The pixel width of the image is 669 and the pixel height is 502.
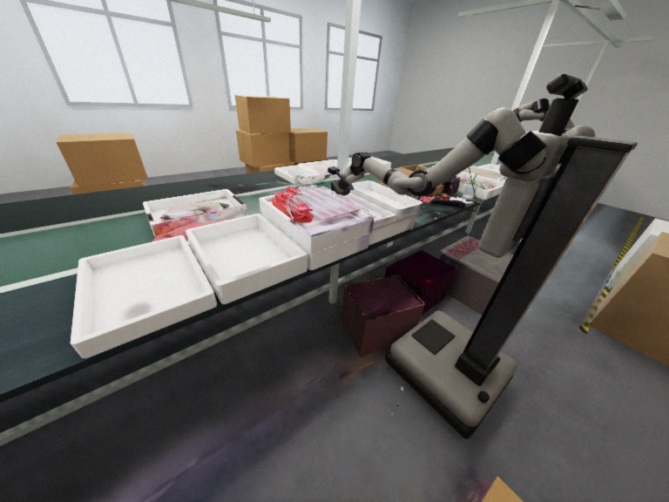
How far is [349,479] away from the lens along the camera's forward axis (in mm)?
994

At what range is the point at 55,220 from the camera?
3.654 feet

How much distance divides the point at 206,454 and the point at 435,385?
1.027 meters

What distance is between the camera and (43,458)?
997 millimetres

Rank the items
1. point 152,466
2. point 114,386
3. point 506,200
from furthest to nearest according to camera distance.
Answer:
point 114,386, point 152,466, point 506,200

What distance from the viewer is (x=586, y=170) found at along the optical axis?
686 millimetres

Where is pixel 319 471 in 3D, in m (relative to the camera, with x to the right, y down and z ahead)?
(-0.062, 0.895, 1.009)

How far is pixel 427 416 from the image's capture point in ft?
3.967

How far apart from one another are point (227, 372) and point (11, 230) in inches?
43.24

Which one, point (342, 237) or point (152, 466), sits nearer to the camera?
point (342, 237)

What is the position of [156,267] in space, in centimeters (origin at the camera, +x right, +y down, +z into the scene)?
(-60.8, 5.5, 85.0)

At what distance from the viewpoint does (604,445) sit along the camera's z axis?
3.753 feet

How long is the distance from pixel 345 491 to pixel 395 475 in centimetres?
21.4

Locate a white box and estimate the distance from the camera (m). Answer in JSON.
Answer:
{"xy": [228, 256], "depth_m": 0.925}

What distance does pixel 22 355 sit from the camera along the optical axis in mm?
573

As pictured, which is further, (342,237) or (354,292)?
(354,292)

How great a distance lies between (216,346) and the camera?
1.468 m

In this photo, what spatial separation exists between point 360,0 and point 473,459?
6.354ft
